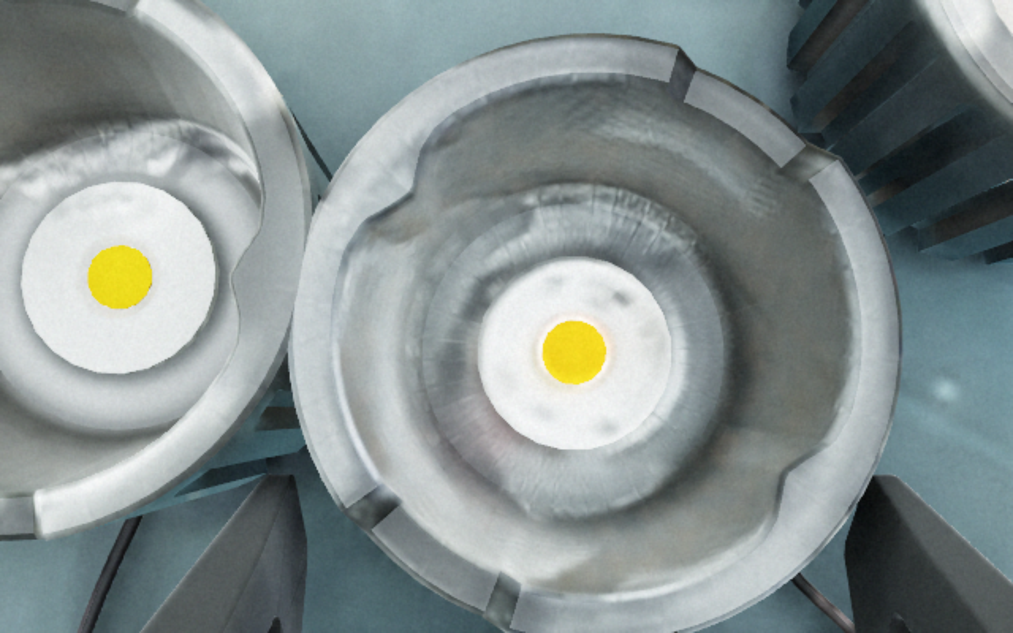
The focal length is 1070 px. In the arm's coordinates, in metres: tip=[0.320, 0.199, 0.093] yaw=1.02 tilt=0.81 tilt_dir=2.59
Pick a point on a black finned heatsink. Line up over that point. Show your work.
Black finned heatsink: pixel (662, 246)
Where the gripper would land: (569, 498)
Gap right in the image ≈ 0.012 m
Gap up in the image ≈ 0.033 m
Image right, in the arm's axes = (cos(yaw), sin(yaw)) = (cos(1.02), sin(1.02)) = (0.523, 0.852)
Image up, in the arm's axes = (-sin(yaw), cos(yaw)) = (-0.852, 0.523)
Move = gap right · image right + gap up · image up = 0.012 · (0.523, 0.852) + 0.033 · (-0.852, 0.523) = (-0.022, 0.027) m
New position = tip + move = (0.320, 0.199) + (-0.022, 0.027) = (0.298, 0.226) m
Length of the move = √((-0.022)² + 0.027²) = 0.035 m
Lined up before moving (within 0.02 m)? 0.035 ≥ 0.02, so no
